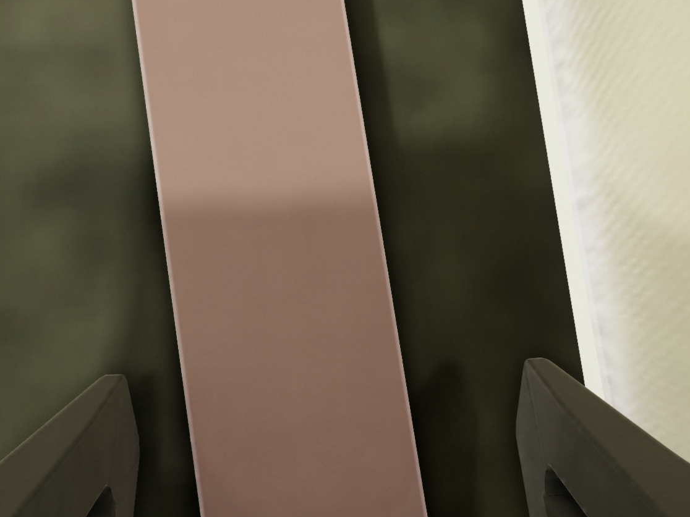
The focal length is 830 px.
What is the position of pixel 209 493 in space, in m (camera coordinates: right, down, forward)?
(-0.018, 0.031, 0.110)

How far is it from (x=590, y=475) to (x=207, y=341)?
52 millimetres

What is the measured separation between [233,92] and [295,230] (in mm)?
21

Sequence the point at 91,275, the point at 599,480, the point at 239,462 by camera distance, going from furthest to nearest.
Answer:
the point at 91,275, the point at 239,462, the point at 599,480

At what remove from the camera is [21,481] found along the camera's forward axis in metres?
0.080

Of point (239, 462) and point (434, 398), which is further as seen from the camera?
point (434, 398)

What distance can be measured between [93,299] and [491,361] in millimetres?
65

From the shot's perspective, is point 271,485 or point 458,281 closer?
point 271,485

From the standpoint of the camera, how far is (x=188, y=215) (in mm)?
114

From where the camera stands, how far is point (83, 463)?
91 millimetres

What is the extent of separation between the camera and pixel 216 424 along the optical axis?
111 millimetres

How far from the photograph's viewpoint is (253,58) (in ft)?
0.387

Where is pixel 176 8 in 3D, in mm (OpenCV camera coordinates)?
(-24, -35, 118)

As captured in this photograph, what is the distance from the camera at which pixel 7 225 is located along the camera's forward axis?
0.130 meters

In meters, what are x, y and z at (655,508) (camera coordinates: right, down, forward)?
(0.027, 0.022, 0.072)

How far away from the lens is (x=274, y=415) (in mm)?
112

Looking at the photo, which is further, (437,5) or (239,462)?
(437,5)

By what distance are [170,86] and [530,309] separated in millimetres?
68

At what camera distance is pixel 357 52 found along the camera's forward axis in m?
0.141

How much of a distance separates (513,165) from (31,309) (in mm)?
82

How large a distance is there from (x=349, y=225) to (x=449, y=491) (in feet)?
0.158

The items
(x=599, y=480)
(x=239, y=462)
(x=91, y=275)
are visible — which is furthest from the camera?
(x=91, y=275)

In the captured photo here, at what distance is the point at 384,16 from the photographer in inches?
5.59
